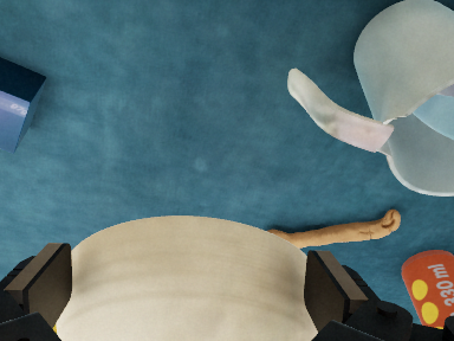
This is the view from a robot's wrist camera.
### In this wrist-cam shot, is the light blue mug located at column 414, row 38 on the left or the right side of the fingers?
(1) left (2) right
2

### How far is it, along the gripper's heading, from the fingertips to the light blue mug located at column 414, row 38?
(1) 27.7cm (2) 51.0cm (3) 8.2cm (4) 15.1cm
3

